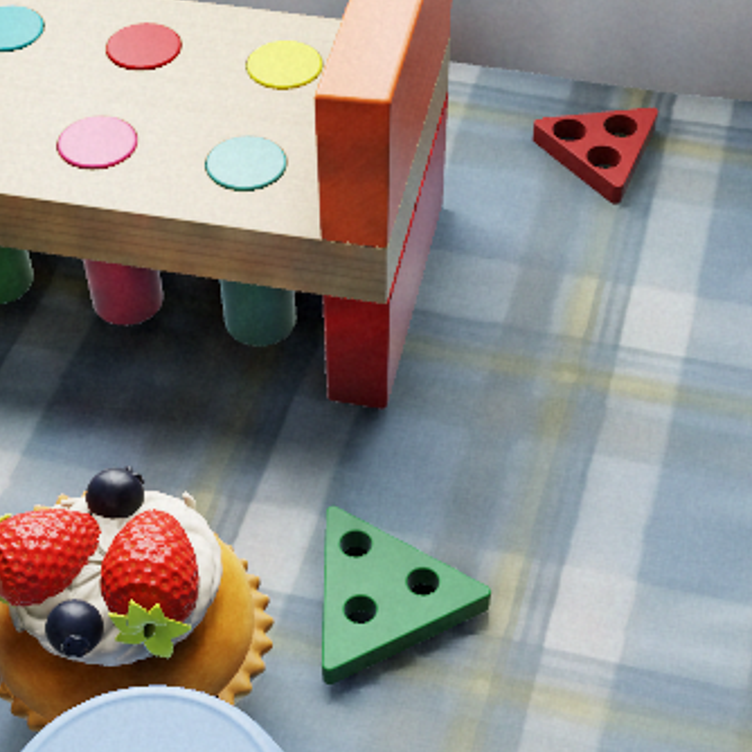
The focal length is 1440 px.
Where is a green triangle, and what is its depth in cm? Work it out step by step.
Position in the image: (379, 588)
Opposite edges: (324, 595), (490, 600)
Apparent size = sqrt((490 - 324)^2 + (600 - 595)^2) = 166 px
Actual size ≈ 4.4 cm
Distance from the camera = focal length * actual size / apparent size = 1440 * 4.4 / 166 = 38.2 cm
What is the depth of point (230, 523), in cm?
40.8
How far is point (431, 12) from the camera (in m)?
0.382
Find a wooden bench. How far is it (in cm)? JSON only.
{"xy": [199, 97], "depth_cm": 41.2}
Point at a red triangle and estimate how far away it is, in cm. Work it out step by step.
Position in the image: (584, 156)
Opposite edges: (552, 117), (641, 159)
Apparent size = sqrt((641 - 552)^2 + (159 - 117)^2) = 98 px
Actual size ≈ 3.4 cm
Distance from the camera = focal length * actual size / apparent size = 1440 * 3.4 / 98 = 50.0 cm
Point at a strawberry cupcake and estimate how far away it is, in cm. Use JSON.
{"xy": [120, 595], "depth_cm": 31.1}
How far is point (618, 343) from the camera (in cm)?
44.5
